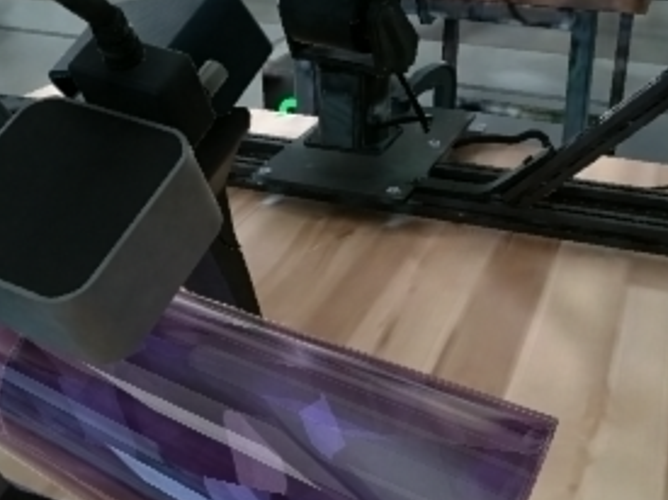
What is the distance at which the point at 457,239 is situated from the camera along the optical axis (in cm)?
63.6

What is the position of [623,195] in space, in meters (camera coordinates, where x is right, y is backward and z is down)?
(0.221, -0.654, -0.042)

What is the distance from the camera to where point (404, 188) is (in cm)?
65.5

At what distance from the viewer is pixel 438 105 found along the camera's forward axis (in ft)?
2.792

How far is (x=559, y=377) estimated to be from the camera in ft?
1.582

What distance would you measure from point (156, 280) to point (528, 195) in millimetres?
499

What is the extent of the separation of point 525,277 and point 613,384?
12.5 cm

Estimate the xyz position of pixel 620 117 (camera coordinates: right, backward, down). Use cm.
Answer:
(19.3, -57.7, -8.9)

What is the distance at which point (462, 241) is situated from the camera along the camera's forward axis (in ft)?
2.075

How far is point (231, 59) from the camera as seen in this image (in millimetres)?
241

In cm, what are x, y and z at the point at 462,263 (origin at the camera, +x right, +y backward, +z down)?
(9.0, -60.3, 0.9)

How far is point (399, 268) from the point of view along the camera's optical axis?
0.598 m

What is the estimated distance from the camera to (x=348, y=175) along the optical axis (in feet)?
2.220

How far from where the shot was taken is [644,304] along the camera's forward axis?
550mm

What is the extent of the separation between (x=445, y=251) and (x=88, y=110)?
46.0 centimetres

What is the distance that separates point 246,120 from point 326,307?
0.317 m

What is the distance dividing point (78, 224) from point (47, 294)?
0.015 meters
